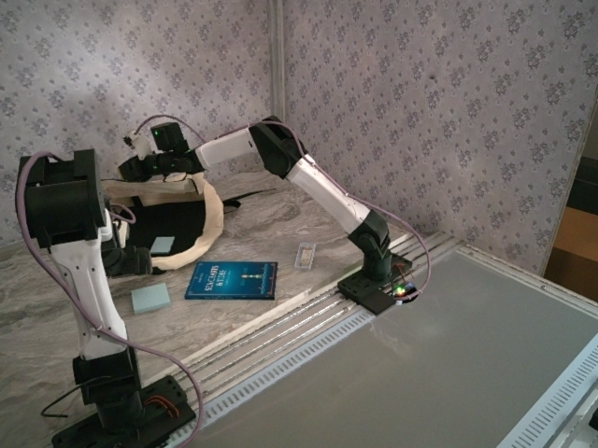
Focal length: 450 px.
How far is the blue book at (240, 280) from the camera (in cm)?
106.0
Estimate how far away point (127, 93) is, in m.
1.309
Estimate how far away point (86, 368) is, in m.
0.645
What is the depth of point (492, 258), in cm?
116.0
